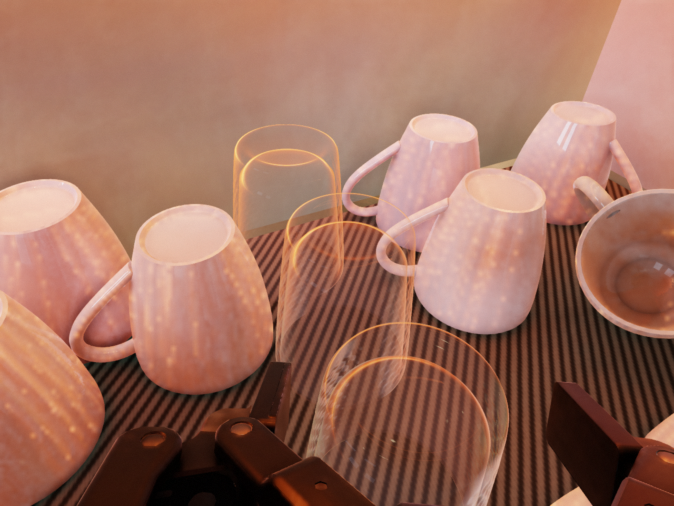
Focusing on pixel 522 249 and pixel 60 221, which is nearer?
pixel 60 221

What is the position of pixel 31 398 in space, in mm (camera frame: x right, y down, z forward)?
(-124, 59, 192)

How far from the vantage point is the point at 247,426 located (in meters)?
0.11

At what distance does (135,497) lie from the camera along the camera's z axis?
0.09 m

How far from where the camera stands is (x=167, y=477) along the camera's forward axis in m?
0.10

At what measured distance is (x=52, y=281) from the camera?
0.23 metres

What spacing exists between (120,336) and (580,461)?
0.24m

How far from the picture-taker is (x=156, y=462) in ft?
0.31

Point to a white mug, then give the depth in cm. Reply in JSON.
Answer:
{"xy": [494, 270], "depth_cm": 26.9}

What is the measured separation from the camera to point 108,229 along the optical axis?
0.26 m

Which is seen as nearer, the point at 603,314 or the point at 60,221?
the point at 60,221

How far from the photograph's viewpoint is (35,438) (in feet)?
0.64

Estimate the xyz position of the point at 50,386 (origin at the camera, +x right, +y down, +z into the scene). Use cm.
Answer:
(-12.1, 5.6, 20.0)

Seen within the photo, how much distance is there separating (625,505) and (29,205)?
273mm

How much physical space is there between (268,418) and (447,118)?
287 mm

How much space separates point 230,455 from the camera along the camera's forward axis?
0.10 meters

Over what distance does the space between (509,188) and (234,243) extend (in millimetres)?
164

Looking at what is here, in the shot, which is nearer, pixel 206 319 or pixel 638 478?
pixel 638 478
